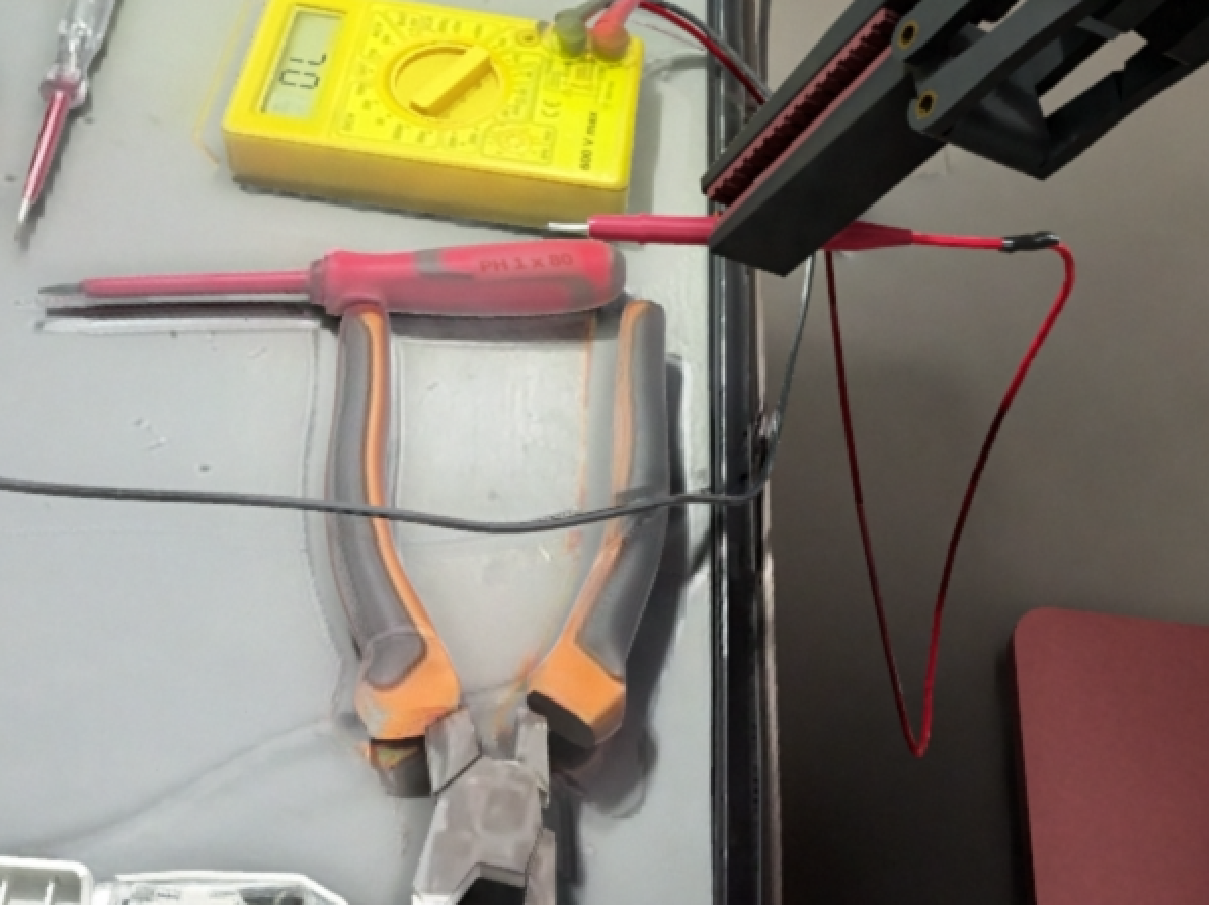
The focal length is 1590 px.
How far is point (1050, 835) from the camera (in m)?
1.042
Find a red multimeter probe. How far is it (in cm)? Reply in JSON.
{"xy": [655, 223], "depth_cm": 38.4}
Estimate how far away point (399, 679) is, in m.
0.376
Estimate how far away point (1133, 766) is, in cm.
107.9
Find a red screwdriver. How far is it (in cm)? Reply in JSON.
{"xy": [440, 278], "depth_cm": 46.0}
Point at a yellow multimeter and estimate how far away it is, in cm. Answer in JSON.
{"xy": [468, 136], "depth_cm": 49.3}
